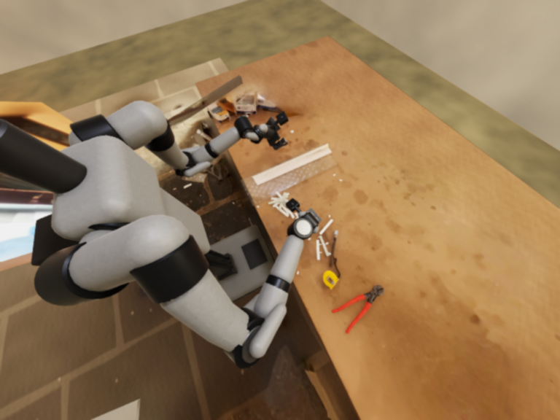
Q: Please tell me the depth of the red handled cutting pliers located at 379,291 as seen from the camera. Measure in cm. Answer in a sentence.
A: The range from the camera to the red handled cutting pliers located at 379,291 is 64.3 cm.
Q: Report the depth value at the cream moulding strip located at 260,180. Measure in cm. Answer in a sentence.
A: From where the picture was taken, the cream moulding strip located at 260,180 is about 87.9 cm away.
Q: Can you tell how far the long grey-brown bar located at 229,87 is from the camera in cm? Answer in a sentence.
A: The camera sees the long grey-brown bar located at 229,87 at a depth of 117.9 cm.
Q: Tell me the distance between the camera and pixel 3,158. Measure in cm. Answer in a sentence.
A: From the viewpoint of this photo, pixel 3,158 is 20.3 cm away.
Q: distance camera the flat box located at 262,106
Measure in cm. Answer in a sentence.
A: The flat box located at 262,106 sits 108.6 cm from the camera.
